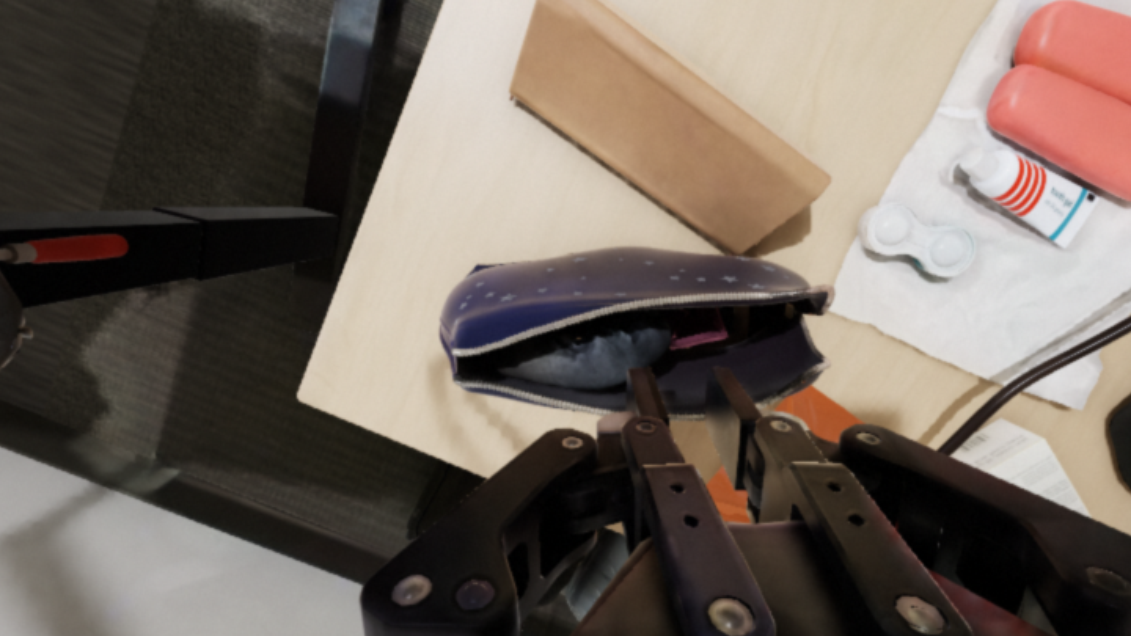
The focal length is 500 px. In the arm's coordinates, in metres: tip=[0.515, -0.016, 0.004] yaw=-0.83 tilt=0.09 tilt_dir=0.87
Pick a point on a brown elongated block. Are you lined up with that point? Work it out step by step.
Brown elongated block: pixel (603, 93)
Going straight down, the gripper lands at: (654, 349)
Offset right in the picture ≈ -0.019 m
Offset up in the picture ≈ 0.118 m
Picture right, in the arm's axes = (cos(yaw), sin(yaw)) = (cos(-0.83), sin(-0.83)) = (0.675, -0.738)
Picture up, in the arm's axes = (-sin(yaw), cos(yaw)) = (0.738, 0.675)
Move = offset right · picture right + offset up · picture up = -0.019 · (0.675, -0.738) + 0.118 · (0.738, 0.675) = (0.074, 0.094) m
Target = tip + move = (0.515, -0.016) + (0.074, 0.094) = (0.589, 0.078) m
Length of the move = √(0.074² + 0.094²) = 0.120 m
Lined up (within 0.02 m)? 0.120 ≥ 0.02, so no
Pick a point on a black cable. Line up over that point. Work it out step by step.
Black cable: pixel (973, 423)
Going straight down, the gripper lands at: (654, 349)
Offset right in the picture ≈ 0.179 m
Offset up in the picture ≈ -0.054 m
Picture right, in the arm's axes = (cos(yaw), sin(yaw)) = (cos(-0.83), sin(-0.83)) = (0.675, -0.738)
Picture up, in the arm's axes = (-sin(yaw), cos(yaw)) = (0.738, 0.675)
Move = offset right · picture right + offset up · picture up = 0.179 · (0.675, -0.738) + (-0.054) · (0.738, 0.675) = (0.081, -0.169) m
Target = tip + move = (0.515, -0.016) + (0.081, -0.169) = (0.596, -0.185) m
Length of the move = √(0.081² + (-0.169)²) = 0.187 m
Lined up to begin with (within 0.02 m)? 0.187 ≥ 0.02, so no
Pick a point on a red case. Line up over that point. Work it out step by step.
Red case: pixel (1046, 38)
Going straight down, the gripper lands at: (654, 349)
Offset right in the picture ≈ 0.216 m
Offset up in the picture ≈ 0.148 m
Picture right, in the arm's axes = (cos(yaw), sin(yaw)) = (cos(-0.83), sin(-0.83)) = (0.675, -0.738)
Picture up, in the arm's axes = (-sin(yaw), cos(yaw)) = (0.738, 0.675)
Move = offset right · picture right + offset up · picture up = 0.216 · (0.675, -0.738) + 0.148 · (0.738, 0.675) = (0.255, -0.060) m
Target = tip + move = (0.515, -0.016) + (0.255, -0.060) = (0.770, -0.076) m
Length of the move = √(0.255² + (-0.060)²) = 0.262 m
Lined up to begin with (within 0.02 m)? 0.262 ≥ 0.02, so no
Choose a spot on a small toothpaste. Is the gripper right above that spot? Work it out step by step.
Small toothpaste: pixel (1009, 184)
Going straight down, the gripper lands at: (654, 349)
Offset right in the picture ≈ 0.204 m
Offset up in the picture ≈ 0.072 m
Picture right, in the arm's axes = (cos(yaw), sin(yaw)) = (cos(-0.83), sin(-0.83)) = (0.675, -0.738)
Picture up, in the arm's axes = (-sin(yaw), cos(yaw)) = (0.738, 0.675)
Move = offset right · picture right + offset up · picture up = 0.204 · (0.675, -0.738) + 0.072 · (0.738, 0.675) = (0.191, -0.102) m
Target = tip + move = (0.515, -0.016) + (0.191, -0.102) = (0.706, -0.118) m
Length of the move = √(0.191² + (-0.102)²) = 0.217 m
Lined up (within 0.02 m)? 0.217 ≥ 0.02, so no
